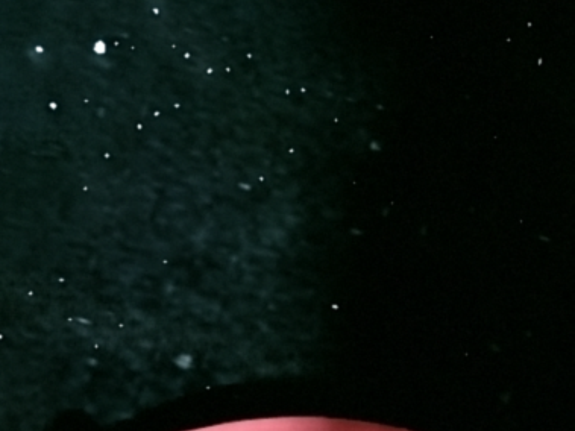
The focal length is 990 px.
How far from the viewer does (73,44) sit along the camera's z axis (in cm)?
26.9

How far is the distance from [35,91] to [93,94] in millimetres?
14

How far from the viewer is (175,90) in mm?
271

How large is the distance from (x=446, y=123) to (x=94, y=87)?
3.80 inches

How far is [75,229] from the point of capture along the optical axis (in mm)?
262

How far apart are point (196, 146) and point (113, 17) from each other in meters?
0.042

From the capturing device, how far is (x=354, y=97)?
27.7 centimetres

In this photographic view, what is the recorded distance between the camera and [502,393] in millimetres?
269

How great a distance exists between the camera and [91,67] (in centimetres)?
26.9

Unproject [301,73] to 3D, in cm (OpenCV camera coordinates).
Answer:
(0.4, -4.0, 27.6)

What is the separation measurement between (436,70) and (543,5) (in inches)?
1.61

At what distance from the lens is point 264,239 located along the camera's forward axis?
10.54 inches

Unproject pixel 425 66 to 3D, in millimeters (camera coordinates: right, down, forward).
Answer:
(40, -43, 281)

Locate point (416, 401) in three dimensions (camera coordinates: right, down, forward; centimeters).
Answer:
(3.5, 4.9, 26.6)

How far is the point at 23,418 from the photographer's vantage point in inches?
10.00

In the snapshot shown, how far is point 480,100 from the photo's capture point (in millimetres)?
281
